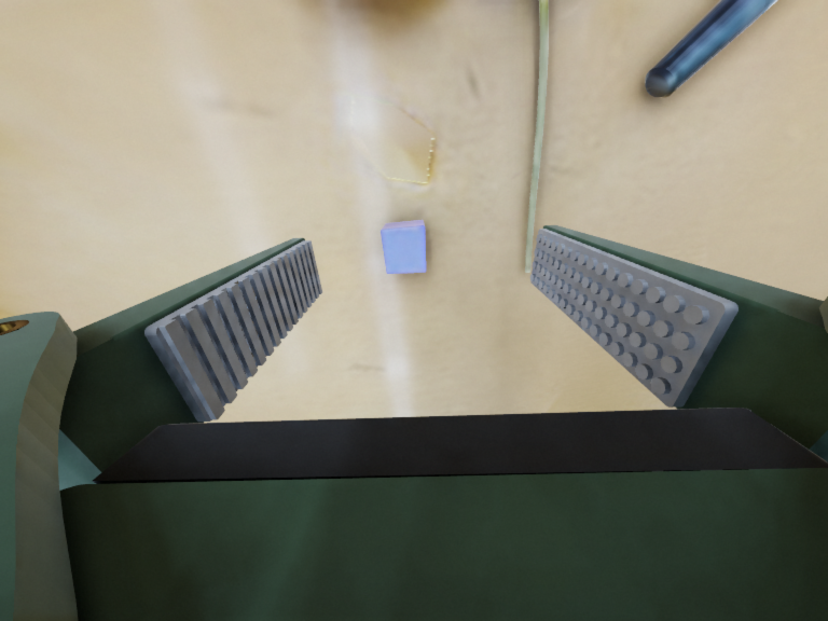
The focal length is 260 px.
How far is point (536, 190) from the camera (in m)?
0.171
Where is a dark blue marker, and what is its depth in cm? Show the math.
Pixel: (699, 37)
Endpoints: (694, 26), (718, 52)
Apparent size = sqrt((718 - 694)**2 + (52 - 26)**2) = 35 px
Physical size ~ 1.8 cm
Distance = focal length * physical size / apparent size = 260 * 1.8 / 35 = 13.4 cm
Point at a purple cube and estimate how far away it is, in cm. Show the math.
Pixel: (409, 236)
Endpoints: (402, 222), (405, 272)
Apparent size = sqrt((405 - 402)**2 + (272 - 222)**2) = 50 px
Physical size ~ 3.3 cm
Distance = focal length * physical size / apparent size = 260 * 3.3 / 50 = 17.2 cm
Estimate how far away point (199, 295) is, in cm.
5.3
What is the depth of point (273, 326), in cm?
7.3
